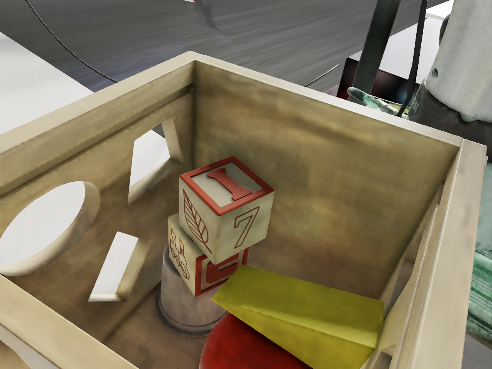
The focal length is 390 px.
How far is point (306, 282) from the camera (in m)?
0.169
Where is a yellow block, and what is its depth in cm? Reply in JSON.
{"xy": [271, 310], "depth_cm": 15.2}
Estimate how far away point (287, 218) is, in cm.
20.9
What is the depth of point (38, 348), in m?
0.088
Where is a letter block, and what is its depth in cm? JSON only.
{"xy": [224, 216], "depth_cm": 15.1}
